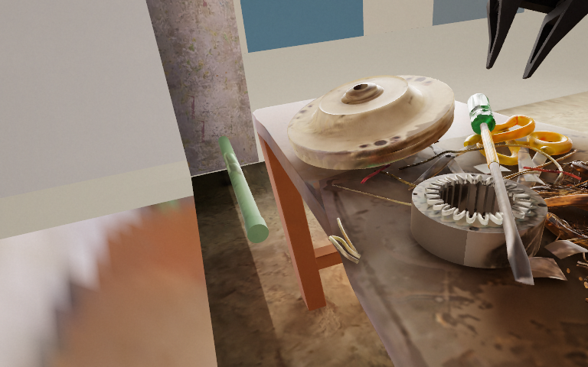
Work out how far the slotted stator ring near (454, 193) is from the camera's viewpoint.
Roughly 30.6 cm.

Let me know the depth of the spot at pixel (358, 276).
It's 26.2 cm away.

So which is further, the open yellow handled scissors near (527, 130) or the film scrap near (560, 248)?
The open yellow handled scissors is deeper.

For the log: distance between the slotted stator ring near (454, 193) and the film scrap near (560, 248)?
The distance is about 8.2 cm.

Figure out whether the spot at pixel (409, 258) or the green handled screwdriver near (479, 113) is nearer the camera.
The spot at pixel (409, 258), it seems.

the camera and the cream fan motor casing near (392, 104) more than 20 cm apart?
yep

Depth to the spot at pixel (509, 25), please.
Around 35.4 cm.

